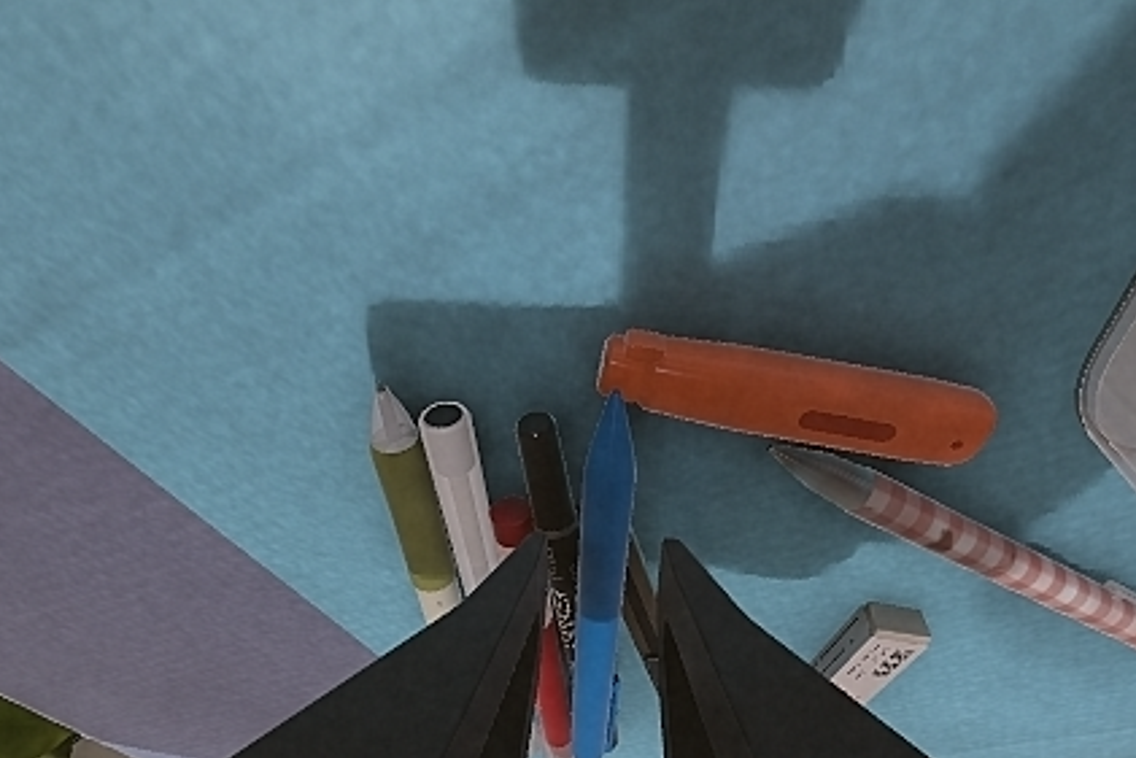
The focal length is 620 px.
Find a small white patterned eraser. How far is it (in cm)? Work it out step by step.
Pixel: (883, 635)
Endpoints: (847, 620), (898, 671)
Apparent span = sqrt((898 - 847)^2 + (671 - 620)^2) = 72 px
Real span: about 1.9 cm
Depth = focal length * real span / apparent span = 620 * 1.9 / 72 = 16.4 cm
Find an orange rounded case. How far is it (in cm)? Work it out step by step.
Pixel: (905, 403)
Endpoints: (599, 363), (989, 431)
Apparent span = sqrt((989 - 599)^2 + (431 - 363)^2) = 396 px
Real span: about 7.1 cm
Depth = focal length * real span / apparent span = 620 * 7.1 / 396 = 11.1 cm
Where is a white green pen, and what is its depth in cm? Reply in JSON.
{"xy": [424, 546], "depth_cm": 14.2}
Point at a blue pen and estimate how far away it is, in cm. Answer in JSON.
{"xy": [613, 521], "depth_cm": 12.3}
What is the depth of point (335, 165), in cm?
9.8
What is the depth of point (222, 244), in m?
0.107
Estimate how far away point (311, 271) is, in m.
0.110
